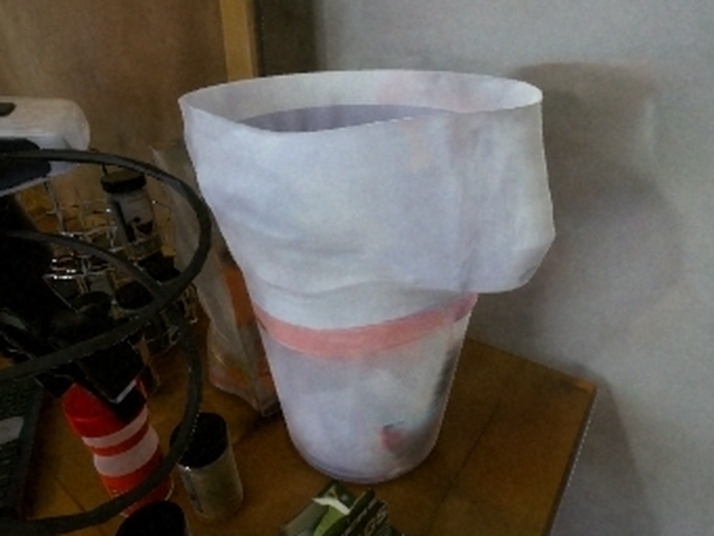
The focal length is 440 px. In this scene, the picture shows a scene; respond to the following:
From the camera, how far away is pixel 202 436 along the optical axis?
0.34 m

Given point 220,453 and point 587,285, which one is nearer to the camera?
point 220,453

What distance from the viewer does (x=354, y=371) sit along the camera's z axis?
31.2cm

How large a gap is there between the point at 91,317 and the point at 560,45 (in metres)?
0.45

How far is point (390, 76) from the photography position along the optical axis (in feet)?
1.31

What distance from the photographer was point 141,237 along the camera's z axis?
1.589 ft

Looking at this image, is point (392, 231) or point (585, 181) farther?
point (585, 181)

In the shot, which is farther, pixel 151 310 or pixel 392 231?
pixel 392 231

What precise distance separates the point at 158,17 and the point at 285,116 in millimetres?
295

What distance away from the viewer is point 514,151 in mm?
224

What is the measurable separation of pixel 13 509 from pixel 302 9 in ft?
2.01

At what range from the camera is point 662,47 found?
37.4cm

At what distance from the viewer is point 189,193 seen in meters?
0.18

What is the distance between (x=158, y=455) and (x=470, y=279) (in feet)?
1.00

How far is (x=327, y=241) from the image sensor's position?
0.770ft

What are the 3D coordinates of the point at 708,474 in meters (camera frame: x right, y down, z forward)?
(0.400, 0.237, 0.506)

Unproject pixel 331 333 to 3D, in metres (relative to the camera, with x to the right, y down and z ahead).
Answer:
(-0.018, 0.044, 0.288)
